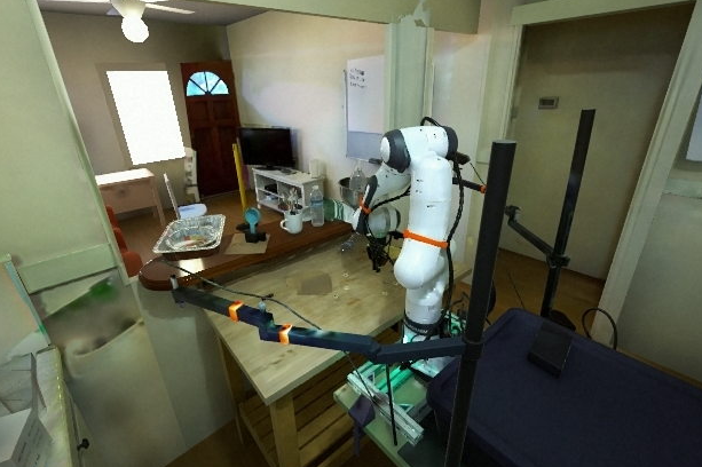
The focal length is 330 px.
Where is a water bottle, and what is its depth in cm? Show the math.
Location: (317, 222)
Endpoints: (315, 190), (318, 226)
Apparent span = sqrt((318 - 315)^2 + (226 - 190)^2) = 36 px
Real span ≈ 18.2 cm
Depth = focal length * real span / apparent span = 330 * 18.2 / 36 = 166.8 cm
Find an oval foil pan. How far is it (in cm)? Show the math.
Location: (181, 231)
Endpoints: (167, 239), (218, 234)
Apparent span = sqrt((218 - 167)^2 + (239 - 234)^2) = 51 px
Real span ≈ 21.6 cm
Depth = focal length * real span / apparent span = 330 * 21.6 / 51 = 139.8 cm
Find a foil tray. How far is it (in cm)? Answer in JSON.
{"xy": [220, 219], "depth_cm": 157.6}
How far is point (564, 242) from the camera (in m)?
0.927
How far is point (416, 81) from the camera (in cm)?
214.8
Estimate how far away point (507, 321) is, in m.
1.004
